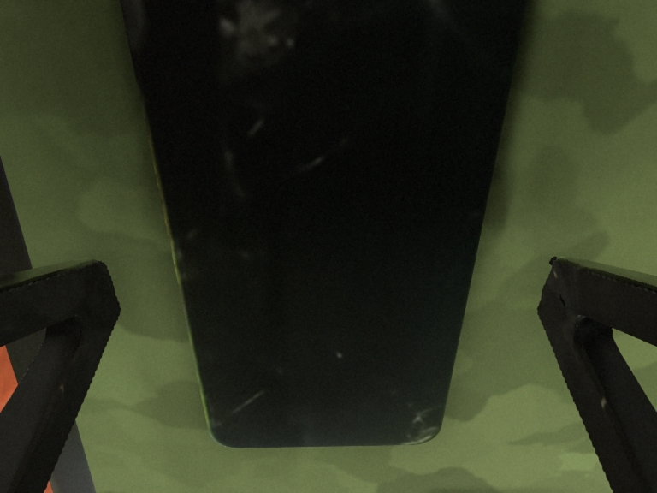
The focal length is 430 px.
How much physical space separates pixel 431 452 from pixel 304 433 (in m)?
0.046

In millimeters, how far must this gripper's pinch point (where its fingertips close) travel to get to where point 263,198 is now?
24

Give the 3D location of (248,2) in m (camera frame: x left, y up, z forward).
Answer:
(0.014, 0.044, 0.077)

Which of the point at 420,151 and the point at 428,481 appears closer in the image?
the point at 420,151

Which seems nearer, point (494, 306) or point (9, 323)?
point (9, 323)

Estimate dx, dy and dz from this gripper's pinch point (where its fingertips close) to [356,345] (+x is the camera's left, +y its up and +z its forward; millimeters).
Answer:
(-8, -20, 28)

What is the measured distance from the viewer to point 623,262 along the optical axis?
0.374ft

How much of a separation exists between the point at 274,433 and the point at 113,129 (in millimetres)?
99

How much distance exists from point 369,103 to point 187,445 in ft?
0.408

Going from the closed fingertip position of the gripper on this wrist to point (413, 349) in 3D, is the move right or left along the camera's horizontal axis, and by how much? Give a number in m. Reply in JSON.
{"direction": "right", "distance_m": 0.024}

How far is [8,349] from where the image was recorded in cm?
12.5

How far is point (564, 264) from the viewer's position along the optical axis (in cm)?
8.1

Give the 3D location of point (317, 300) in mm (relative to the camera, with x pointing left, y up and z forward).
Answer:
(3, -14, 111)

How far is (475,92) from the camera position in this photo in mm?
86

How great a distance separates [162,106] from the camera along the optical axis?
0.282ft

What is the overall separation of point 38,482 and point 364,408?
8.6cm

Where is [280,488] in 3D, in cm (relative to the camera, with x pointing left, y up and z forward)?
(1.8, -8.8, 15.7)

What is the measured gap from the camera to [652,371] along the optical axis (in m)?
0.133

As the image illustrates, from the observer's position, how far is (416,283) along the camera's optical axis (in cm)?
10.9

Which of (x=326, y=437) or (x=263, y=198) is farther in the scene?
(x=326, y=437)

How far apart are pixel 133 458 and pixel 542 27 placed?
0.171m

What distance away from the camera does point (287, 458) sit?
149 mm

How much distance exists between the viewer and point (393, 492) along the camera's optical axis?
0.159m

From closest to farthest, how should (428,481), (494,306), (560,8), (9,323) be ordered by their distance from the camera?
(9,323) < (560,8) < (494,306) < (428,481)

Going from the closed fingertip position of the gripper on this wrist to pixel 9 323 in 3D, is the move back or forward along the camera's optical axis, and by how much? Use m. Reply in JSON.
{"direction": "back", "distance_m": 0.030}

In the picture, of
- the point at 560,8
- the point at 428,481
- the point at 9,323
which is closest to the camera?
the point at 9,323

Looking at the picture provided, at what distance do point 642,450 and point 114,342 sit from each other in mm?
123
